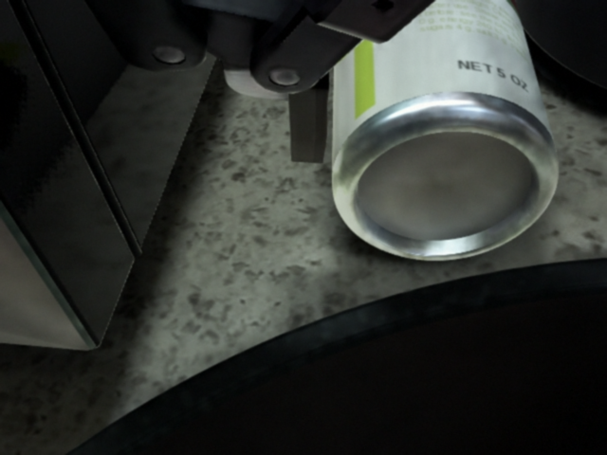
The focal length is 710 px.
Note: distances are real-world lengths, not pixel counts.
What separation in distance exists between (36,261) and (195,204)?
88 millimetres

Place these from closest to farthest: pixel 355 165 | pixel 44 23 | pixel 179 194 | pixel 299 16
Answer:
pixel 299 16 < pixel 44 23 < pixel 355 165 < pixel 179 194

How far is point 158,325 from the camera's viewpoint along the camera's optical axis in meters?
0.187

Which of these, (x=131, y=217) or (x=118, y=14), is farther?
(x=131, y=217)

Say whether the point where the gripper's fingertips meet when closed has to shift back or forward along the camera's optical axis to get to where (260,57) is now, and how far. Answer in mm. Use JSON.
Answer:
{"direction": "back", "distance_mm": 56}

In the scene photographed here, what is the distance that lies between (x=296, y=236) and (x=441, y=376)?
93 millimetres

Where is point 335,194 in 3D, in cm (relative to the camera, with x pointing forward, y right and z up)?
(17.0, 0.8, 0.8)

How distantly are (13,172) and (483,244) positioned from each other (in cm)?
11.3

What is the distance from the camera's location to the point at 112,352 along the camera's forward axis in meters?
0.183

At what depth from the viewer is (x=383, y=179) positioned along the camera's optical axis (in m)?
0.170

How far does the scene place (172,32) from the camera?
10.5 cm

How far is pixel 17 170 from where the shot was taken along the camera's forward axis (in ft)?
0.395

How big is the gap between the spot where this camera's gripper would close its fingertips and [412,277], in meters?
0.040

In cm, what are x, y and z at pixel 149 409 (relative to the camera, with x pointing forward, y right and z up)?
(10.3, -2.2, -2.6)

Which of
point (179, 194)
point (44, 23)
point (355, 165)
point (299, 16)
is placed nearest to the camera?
point (299, 16)

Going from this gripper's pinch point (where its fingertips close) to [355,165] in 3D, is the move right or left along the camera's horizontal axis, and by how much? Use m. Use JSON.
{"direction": "left", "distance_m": 0.026}

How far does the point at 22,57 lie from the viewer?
0.394 ft

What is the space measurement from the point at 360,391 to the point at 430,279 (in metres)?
0.079

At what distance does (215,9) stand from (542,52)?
15.6 cm

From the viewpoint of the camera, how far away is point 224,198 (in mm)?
214

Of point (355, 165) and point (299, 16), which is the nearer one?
point (299, 16)

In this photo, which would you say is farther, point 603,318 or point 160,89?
point 160,89

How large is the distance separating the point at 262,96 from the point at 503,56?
0.062 metres

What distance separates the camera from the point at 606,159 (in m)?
0.205

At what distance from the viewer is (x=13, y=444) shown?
0.169 m

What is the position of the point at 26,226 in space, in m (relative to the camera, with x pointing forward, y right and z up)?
(0.124, -0.048, 0.000)

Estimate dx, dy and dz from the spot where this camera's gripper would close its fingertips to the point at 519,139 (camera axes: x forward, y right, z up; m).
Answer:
(-0.017, 0.009, -0.002)
